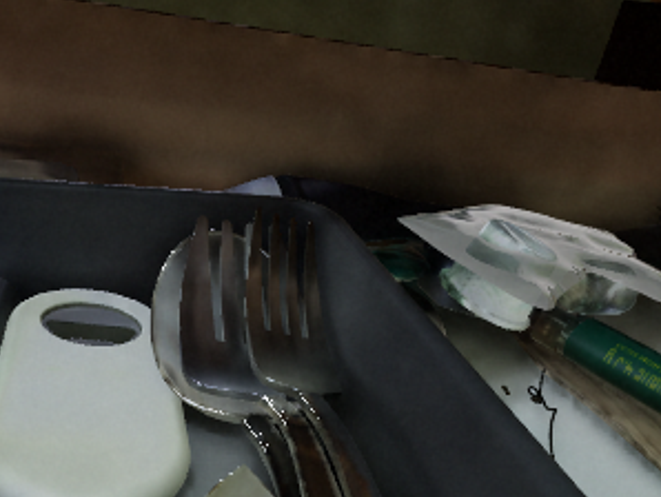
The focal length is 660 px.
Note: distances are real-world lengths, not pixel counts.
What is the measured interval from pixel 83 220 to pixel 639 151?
28.7 centimetres

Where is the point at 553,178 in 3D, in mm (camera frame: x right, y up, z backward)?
(113, 33, -363)

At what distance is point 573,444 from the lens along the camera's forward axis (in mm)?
216

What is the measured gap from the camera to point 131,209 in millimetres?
218

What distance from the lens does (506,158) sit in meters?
0.353

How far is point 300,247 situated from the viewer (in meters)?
0.235

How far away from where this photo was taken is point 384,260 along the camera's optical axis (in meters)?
0.262

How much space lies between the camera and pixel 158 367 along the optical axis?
0.570 ft

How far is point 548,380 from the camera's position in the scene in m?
0.254

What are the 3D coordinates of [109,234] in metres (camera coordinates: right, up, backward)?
(-0.074, 0.004, -0.217)

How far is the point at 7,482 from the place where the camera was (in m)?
0.124

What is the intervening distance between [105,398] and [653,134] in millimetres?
315

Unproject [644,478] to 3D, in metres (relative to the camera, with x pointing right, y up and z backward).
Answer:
(0.096, -0.072, -0.206)

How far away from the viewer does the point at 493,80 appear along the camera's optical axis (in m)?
0.336
